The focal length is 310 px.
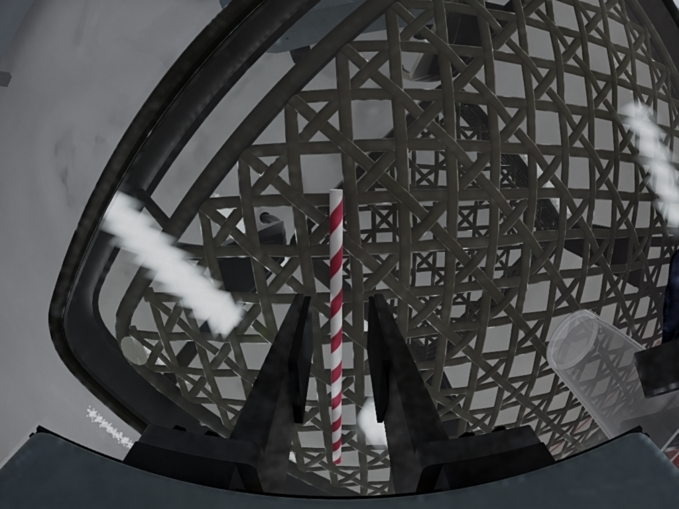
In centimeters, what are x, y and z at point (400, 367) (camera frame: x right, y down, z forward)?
(1.8, 3.3, 8.5)

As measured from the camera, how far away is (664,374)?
0.087 m

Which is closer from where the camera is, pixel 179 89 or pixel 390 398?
pixel 390 398

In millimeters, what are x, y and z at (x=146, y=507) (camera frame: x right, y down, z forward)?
(-30, 40, 31)

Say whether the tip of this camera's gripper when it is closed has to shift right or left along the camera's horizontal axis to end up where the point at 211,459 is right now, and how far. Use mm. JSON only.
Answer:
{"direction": "left", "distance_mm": 24}

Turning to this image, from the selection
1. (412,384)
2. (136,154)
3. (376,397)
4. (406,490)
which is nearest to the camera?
(406,490)

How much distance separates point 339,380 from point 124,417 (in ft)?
0.652

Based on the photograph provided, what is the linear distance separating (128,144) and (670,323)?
45.6cm

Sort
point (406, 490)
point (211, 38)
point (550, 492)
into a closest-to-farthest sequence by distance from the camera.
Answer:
point (550, 492) < point (406, 490) < point (211, 38)

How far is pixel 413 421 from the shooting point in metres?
0.064

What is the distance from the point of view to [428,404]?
6.9 cm

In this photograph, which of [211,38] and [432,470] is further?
[211,38]

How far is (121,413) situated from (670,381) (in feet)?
1.241

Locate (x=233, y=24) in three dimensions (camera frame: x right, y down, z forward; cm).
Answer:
(-5.6, -12.3, 13.0)

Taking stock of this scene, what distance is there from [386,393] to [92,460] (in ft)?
0.265

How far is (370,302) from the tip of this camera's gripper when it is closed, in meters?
0.021

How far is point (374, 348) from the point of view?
0.370ft

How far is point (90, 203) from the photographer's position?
151 mm

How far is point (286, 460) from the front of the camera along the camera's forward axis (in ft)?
0.258

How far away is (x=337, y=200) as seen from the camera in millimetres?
153

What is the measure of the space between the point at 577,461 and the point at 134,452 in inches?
3.35

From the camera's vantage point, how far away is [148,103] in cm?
13.6

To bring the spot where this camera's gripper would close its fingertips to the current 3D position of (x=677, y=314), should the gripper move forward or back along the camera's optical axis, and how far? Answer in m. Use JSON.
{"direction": "forward", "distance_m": 0.024}

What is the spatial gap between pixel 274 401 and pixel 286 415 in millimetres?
16

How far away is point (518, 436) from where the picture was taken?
0.166ft

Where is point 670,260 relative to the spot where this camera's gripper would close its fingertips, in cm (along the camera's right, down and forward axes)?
(29.3, -2.7, 2.3)
